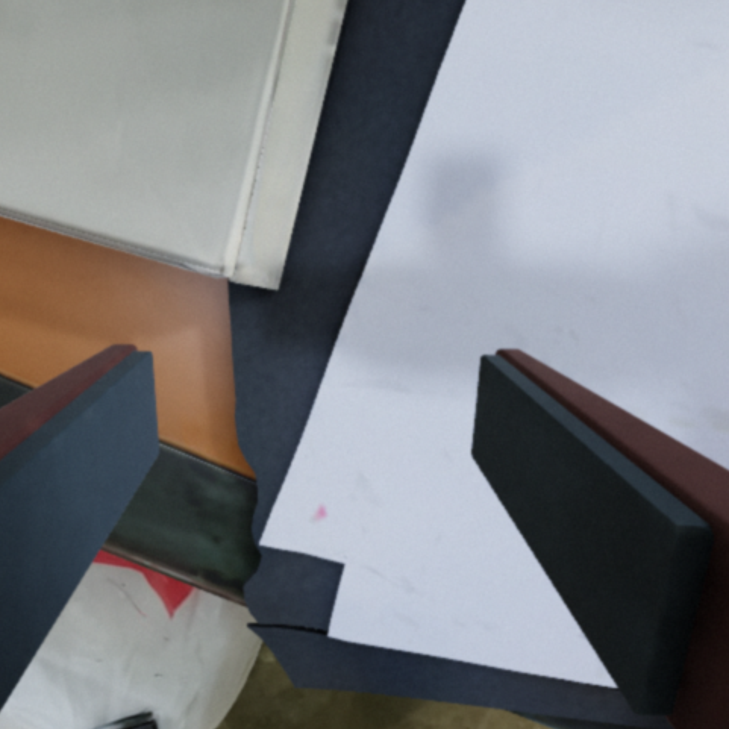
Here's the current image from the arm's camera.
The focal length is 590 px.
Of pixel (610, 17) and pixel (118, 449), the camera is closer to pixel (118, 449).
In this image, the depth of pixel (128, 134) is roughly 213 mm.
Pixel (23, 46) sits 204 mm from the camera.
